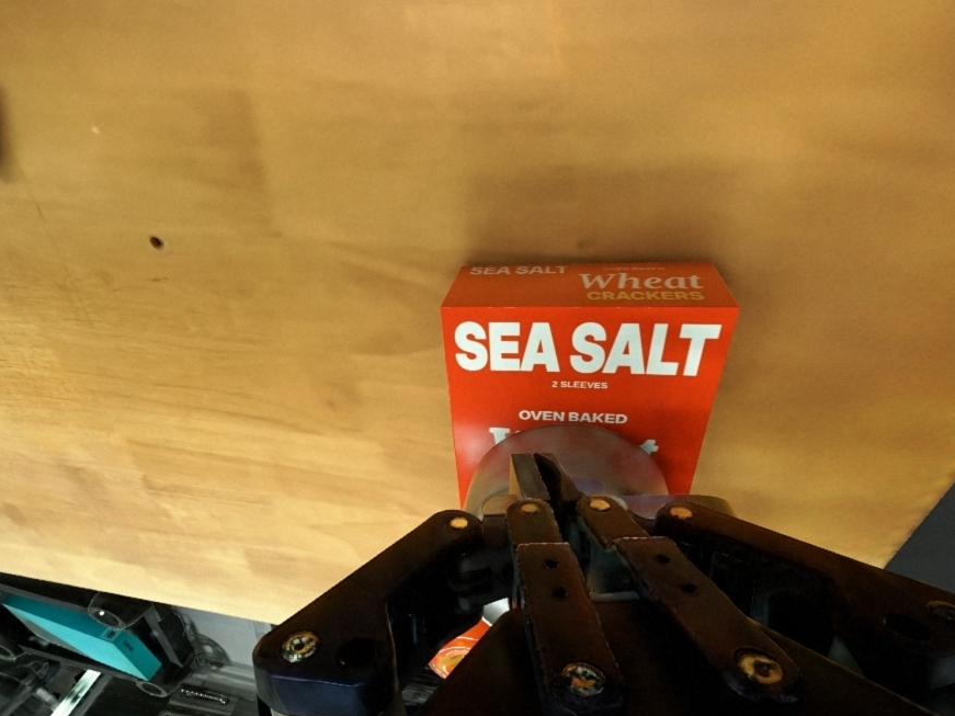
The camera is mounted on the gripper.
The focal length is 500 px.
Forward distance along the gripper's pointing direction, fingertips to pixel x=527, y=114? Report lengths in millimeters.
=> Around 119mm forward.
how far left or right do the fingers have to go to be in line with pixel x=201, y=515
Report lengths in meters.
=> Estimate: 0.258m to the left.
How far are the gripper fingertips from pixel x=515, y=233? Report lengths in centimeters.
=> approx 15.9cm
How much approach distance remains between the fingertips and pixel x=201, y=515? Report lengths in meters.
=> Still 0.287m.
